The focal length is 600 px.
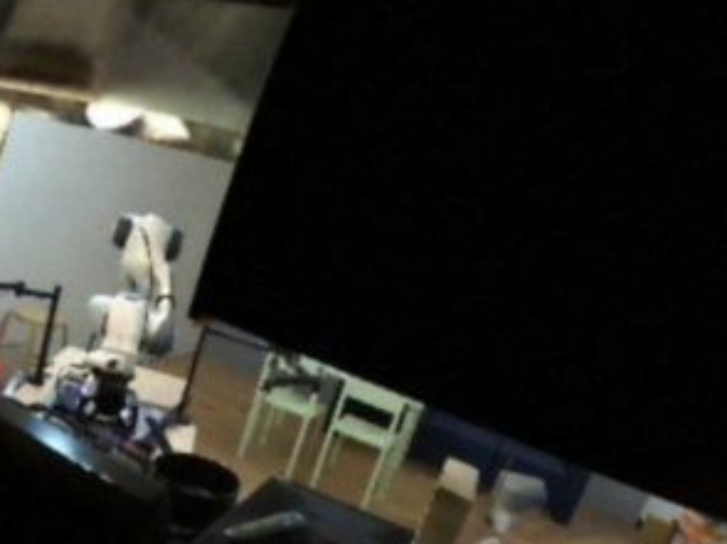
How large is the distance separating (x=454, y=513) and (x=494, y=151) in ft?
1.646

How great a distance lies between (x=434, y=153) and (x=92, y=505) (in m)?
0.620

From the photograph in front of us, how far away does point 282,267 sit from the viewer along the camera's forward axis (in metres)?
0.625

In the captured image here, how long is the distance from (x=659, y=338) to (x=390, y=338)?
0.271 metres

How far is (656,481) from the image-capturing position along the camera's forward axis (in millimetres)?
530

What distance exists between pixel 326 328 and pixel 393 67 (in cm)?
28.4

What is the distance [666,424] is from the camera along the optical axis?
532mm

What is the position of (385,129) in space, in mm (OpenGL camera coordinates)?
(22, 148, -608)

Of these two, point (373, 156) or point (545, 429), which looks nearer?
point (545, 429)

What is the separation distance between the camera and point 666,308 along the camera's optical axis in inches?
21.19

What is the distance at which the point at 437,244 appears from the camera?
59.0cm

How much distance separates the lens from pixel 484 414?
0.572 meters

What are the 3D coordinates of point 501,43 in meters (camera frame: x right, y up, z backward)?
(0.141, 0.243, -0.586)

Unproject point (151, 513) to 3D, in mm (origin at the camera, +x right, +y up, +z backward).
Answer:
(-279, -306, -696)

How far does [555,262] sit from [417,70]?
0.798 feet

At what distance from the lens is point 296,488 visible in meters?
1.020

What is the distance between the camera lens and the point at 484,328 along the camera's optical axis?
1.891ft

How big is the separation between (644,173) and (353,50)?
0.327 meters

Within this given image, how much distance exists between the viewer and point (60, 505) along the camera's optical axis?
2.341 feet
